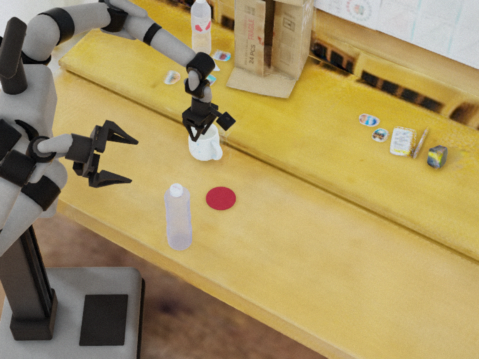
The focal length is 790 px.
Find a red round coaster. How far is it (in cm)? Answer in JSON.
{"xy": [221, 193], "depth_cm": 234.9}
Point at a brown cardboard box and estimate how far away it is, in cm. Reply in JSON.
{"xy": [265, 56], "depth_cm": 268.1}
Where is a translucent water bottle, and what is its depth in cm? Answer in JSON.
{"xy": [177, 217], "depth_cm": 209.9}
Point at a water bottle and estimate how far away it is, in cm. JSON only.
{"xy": [201, 18], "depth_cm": 255.5}
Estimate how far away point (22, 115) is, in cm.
183.8
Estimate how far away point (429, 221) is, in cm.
223.3
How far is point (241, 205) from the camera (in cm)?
232.6
